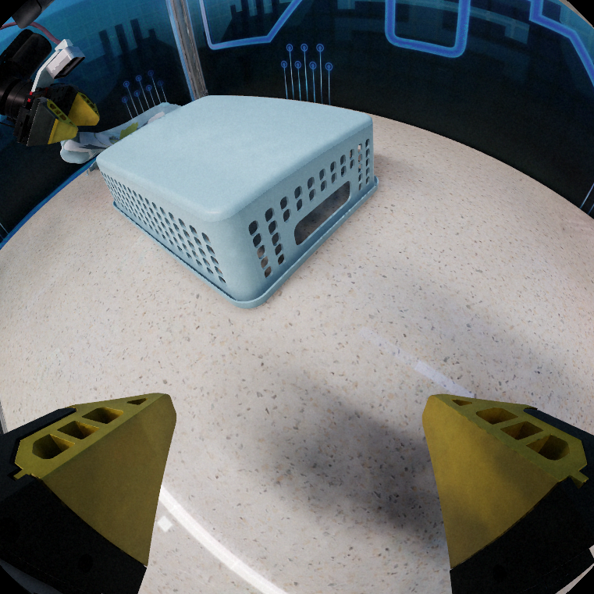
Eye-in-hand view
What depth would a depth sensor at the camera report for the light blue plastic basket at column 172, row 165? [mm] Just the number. 186
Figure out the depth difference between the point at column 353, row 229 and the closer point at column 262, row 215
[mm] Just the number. 77
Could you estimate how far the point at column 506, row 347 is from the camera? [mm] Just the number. 167
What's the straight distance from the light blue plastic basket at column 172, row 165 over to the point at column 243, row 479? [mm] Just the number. 229
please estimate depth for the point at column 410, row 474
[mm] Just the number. 131
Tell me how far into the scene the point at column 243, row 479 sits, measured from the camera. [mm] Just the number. 138
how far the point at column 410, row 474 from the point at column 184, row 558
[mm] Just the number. 151
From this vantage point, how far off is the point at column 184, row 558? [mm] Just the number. 106
